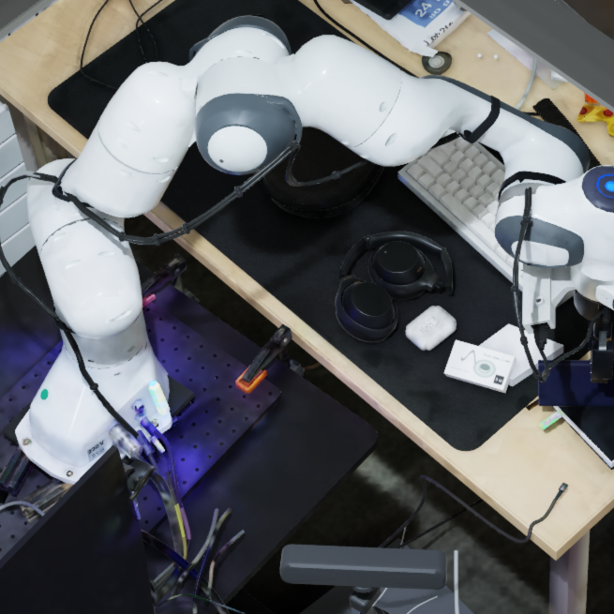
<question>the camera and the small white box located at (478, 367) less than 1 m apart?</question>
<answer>Nope.</answer>
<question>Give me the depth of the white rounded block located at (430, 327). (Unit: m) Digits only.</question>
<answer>3.16</answer>
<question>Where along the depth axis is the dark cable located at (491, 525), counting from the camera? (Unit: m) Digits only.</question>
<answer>3.03</answer>
